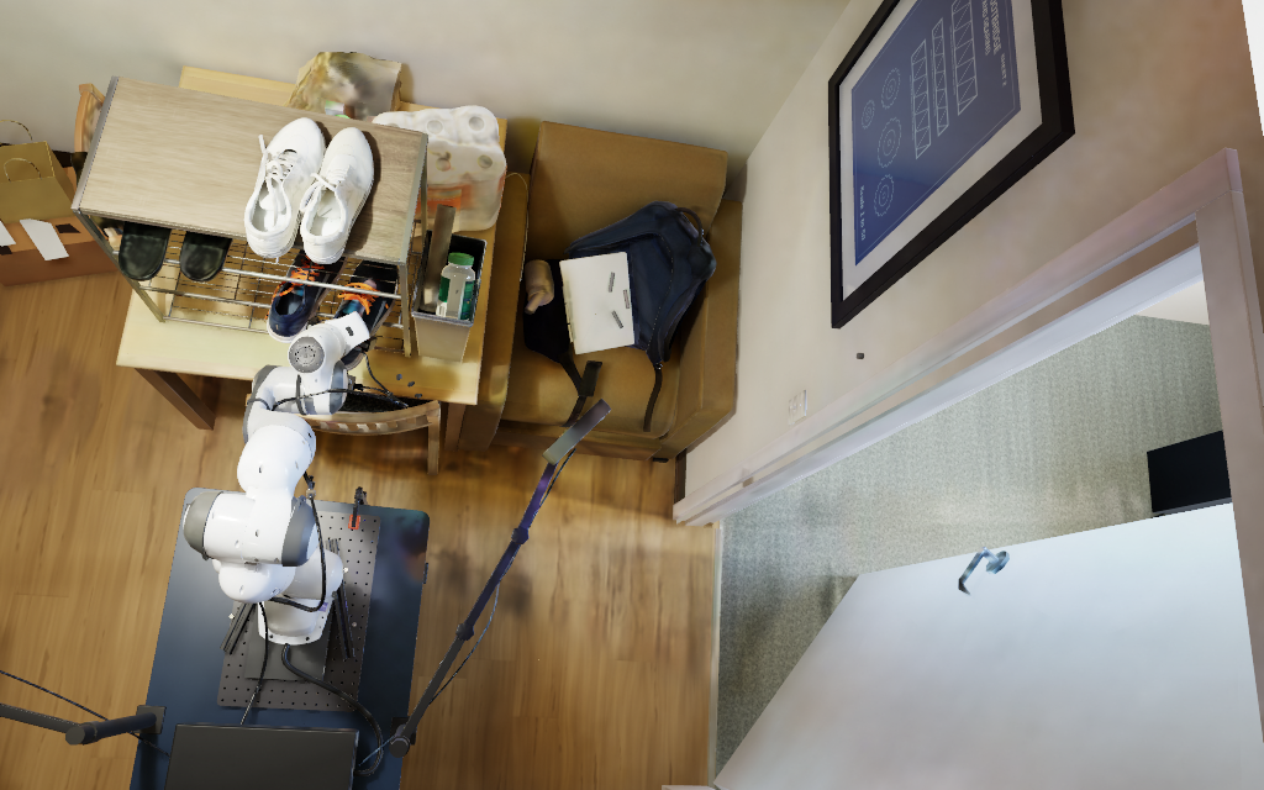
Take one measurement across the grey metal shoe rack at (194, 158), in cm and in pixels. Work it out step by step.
Real size ≈ 63.9 cm
Opposite edges: (76, 187), (412, 248)
Size in pixels = √((412 − 76)² + (248 − 187)²) = 341 px
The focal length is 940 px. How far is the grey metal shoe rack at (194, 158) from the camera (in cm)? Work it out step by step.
Depth = focal length × real size ÷ size in pixels = 940 × 63.9 ÷ 341 = 176.1 cm
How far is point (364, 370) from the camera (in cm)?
245.6
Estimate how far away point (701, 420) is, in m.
2.82
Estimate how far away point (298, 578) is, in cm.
185.3
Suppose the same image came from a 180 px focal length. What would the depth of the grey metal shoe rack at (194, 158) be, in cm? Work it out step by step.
Depth = focal length × real size ÷ size in pixels = 180 × 63.9 ÷ 341 = 33.7 cm
